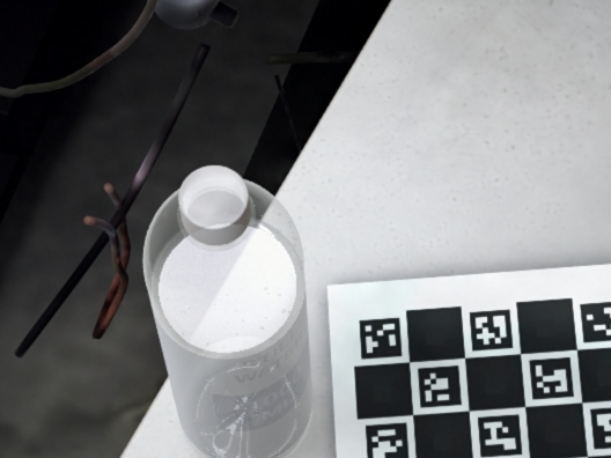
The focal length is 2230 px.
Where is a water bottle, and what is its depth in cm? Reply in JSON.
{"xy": [235, 379], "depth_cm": 104.4}
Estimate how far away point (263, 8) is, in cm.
227.5
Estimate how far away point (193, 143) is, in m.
2.220
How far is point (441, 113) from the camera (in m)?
1.273
